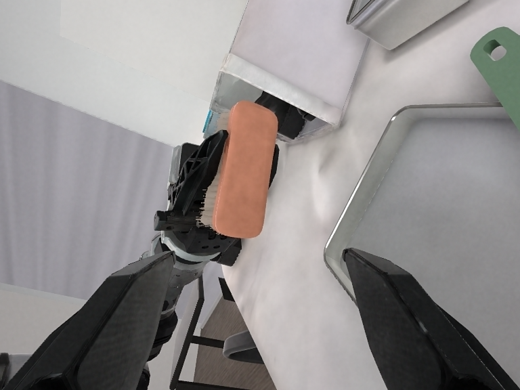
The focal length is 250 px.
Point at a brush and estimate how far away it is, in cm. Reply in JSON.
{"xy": [253, 148], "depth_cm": 16.4}
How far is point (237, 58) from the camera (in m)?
0.308
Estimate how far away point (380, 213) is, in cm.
22.7
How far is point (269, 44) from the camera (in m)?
0.321
